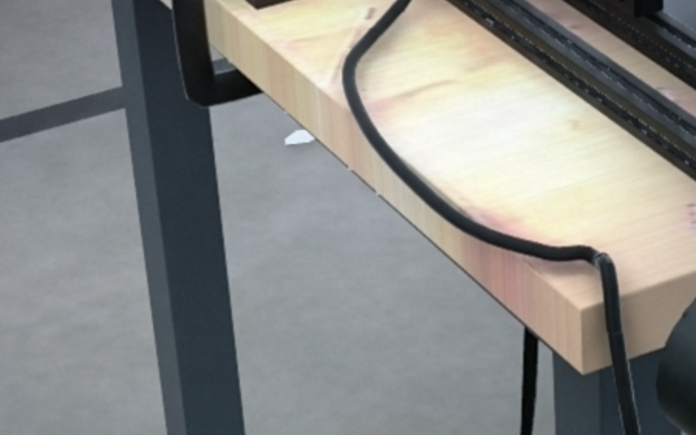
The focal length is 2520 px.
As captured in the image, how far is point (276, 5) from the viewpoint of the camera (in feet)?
5.022

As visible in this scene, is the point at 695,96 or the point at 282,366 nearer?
the point at 695,96

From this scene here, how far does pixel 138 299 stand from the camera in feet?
9.329

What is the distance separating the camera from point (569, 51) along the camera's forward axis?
4.595ft

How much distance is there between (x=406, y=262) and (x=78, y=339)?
0.384 m

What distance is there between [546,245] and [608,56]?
23.4 cm

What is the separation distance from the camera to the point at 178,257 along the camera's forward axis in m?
1.920

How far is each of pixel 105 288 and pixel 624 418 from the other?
5.569ft

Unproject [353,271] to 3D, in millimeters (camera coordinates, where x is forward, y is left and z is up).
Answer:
(2863, -6, -61)

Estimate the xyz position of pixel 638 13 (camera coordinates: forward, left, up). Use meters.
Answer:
(1.432, -0.164, 0.116)

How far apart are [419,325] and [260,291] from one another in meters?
0.200

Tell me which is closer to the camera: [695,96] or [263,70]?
[695,96]

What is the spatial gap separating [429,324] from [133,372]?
0.326 metres

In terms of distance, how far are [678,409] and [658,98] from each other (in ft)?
1.598

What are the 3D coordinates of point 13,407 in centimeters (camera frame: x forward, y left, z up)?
(266.9, 35.4, -20.1)

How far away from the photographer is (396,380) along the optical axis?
8.736 ft

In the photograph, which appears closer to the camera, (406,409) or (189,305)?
(189,305)

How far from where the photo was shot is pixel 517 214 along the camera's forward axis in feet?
4.227

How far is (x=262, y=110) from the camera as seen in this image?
3229 mm

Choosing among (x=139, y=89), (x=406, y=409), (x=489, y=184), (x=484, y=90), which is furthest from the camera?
(x=406, y=409)

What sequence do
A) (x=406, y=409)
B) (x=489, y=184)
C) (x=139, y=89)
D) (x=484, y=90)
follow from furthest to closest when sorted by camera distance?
(x=406, y=409)
(x=139, y=89)
(x=484, y=90)
(x=489, y=184)

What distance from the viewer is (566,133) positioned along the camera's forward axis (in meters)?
1.361

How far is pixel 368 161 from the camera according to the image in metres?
1.394
